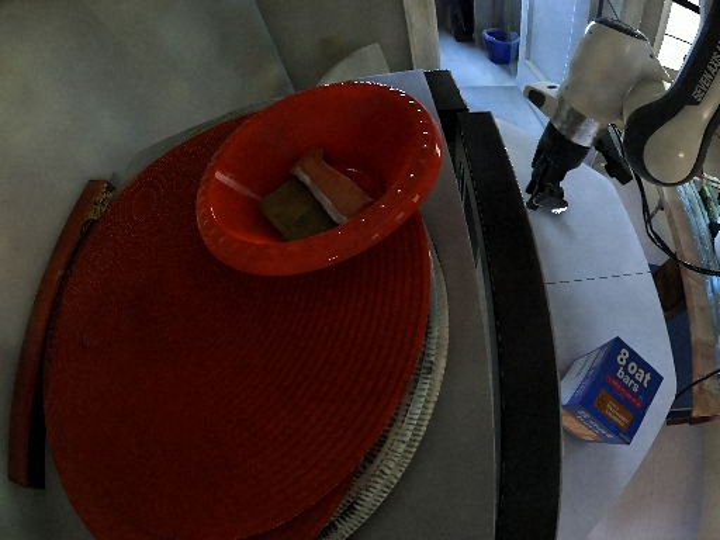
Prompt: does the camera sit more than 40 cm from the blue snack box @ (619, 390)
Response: No.

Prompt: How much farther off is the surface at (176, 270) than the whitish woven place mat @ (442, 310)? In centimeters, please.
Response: Approx. 4.5 cm.

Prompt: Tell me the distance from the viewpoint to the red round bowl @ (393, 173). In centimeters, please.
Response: Approx. 18.2 cm.

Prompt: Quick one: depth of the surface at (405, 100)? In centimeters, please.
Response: Approx. 16.3 cm.

